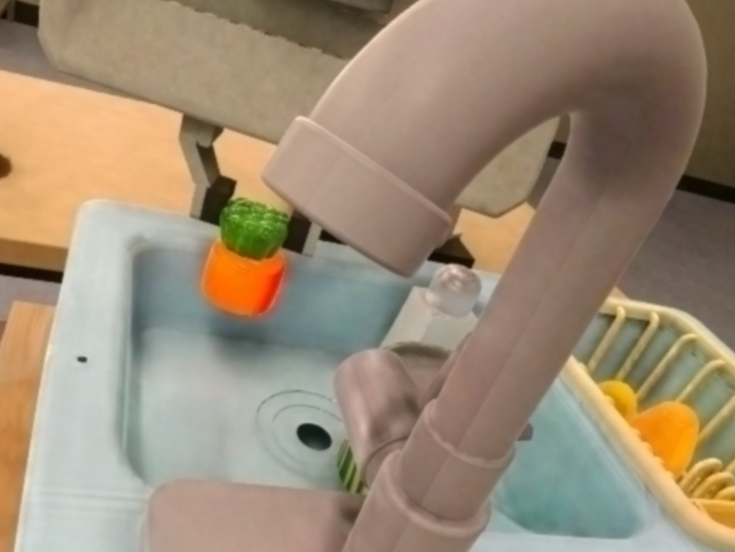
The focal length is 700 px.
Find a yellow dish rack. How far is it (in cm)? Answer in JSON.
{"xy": [724, 505], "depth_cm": 28.0}
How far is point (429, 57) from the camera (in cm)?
7.0
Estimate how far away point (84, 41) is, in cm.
26.6
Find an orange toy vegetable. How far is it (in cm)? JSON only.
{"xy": [249, 279], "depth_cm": 30.5}
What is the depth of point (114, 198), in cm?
60.1
